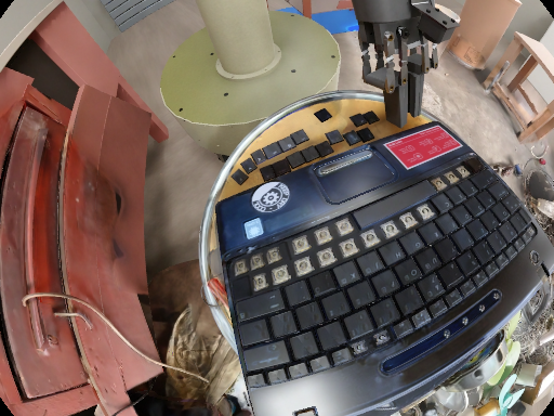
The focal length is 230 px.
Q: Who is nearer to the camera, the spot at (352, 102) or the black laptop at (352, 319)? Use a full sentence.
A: Checking the spot at (352, 102) against the black laptop at (352, 319), the one with less depth is the black laptop at (352, 319).
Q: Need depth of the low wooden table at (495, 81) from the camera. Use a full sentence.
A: The camera depth at the low wooden table at (495, 81) is 729 mm.
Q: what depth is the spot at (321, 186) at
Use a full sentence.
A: The camera is separated from the spot at (321, 186) by 208 mm.
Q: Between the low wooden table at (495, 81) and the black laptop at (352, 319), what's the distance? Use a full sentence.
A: From the low wooden table at (495, 81) to the black laptop at (352, 319) it is 1519 mm.
